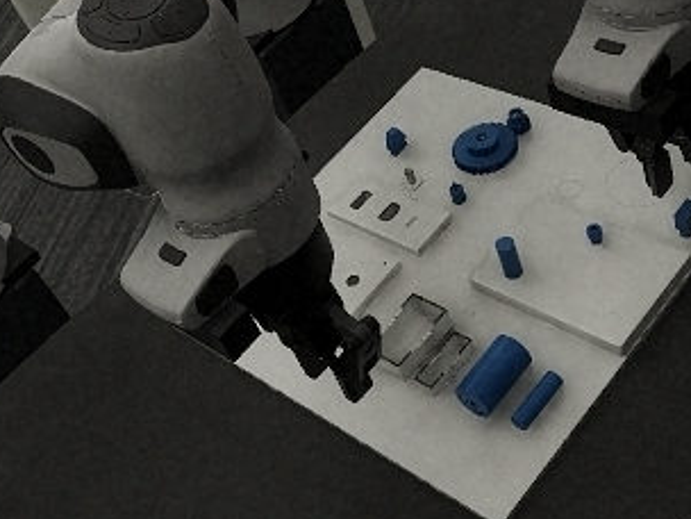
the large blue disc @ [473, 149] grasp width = 6.3 centimeters
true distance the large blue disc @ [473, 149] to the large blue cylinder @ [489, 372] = 26.5 centimeters
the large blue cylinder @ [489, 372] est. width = 3.3 centimeters
